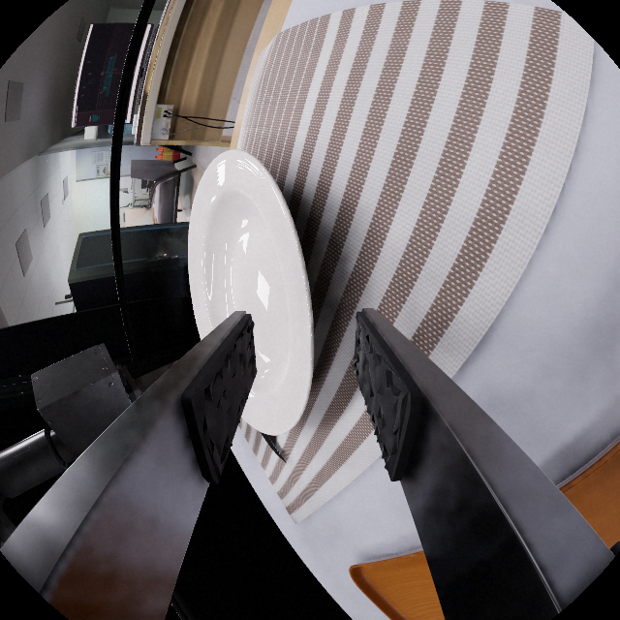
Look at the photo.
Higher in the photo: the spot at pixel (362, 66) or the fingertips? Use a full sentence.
In the photo, the spot at pixel (362, 66) appears higher than the fingertips.
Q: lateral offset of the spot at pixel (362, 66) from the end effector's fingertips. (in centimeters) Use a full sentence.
I need to move sideways to line up with the spot at pixel (362, 66), and the move is 2.9 cm right.
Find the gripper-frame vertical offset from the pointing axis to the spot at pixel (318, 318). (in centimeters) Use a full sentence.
In the tool frame, the vertical correction needed to align with the spot at pixel (318, 318) is 1.2 cm down.
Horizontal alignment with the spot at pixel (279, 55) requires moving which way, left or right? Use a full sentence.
To line up with the spot at pixel (279, 55), the gripper must shift left.
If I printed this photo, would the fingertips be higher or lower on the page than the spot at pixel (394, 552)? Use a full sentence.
In the photo, the fingertips appear higher than the spot at pixel (394, 552).
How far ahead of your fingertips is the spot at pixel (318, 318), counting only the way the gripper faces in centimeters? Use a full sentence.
Along where the gripper points, the separation between its tips and the spot at pixel (318, 318) is 7.2 cm.
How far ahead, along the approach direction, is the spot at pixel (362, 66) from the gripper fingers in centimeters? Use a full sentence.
Ignoring sideways offset, the spot at pixel (362, 66) is ahead of the fingertips along the approach axis by 4.1 cm.
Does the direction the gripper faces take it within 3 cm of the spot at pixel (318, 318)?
yes
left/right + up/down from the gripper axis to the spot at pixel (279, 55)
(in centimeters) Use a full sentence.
Aligning the claw with the spot at pixel (279, 55) in gripper coordinates takes 2.1 cm left and 19.0 cm up.
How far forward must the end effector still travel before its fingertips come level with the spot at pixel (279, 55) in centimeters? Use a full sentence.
The approach depth from the fingertips to the spot at pixel (279, 55) is about 10.4 cm.
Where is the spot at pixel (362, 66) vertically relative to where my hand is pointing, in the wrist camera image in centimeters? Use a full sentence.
The TCP, moving up or down in the tool frame to center on the spot at pixel (362, 66), needs to go 13.1 cm up.
